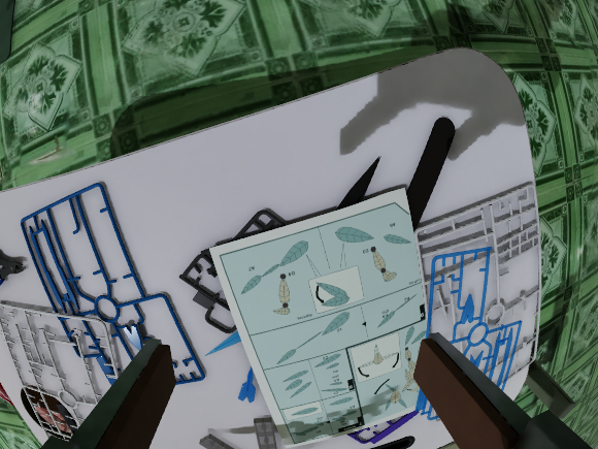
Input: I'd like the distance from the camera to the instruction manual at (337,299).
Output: 22.4 centimeters.
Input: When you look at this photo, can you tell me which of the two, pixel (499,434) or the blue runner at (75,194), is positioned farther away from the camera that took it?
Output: The blue runner at (75,194).
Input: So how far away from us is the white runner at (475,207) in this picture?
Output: 22.4 centimeters.
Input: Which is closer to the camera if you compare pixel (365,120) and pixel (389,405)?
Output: Pixel (365,120).
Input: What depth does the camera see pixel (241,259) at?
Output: 21.2 centimeters.
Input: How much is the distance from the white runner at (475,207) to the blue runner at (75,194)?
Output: 31.7 centimeters.
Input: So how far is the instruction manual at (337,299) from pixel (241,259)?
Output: 7.6 centimeters.
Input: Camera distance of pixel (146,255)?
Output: 21.1 centimeters.
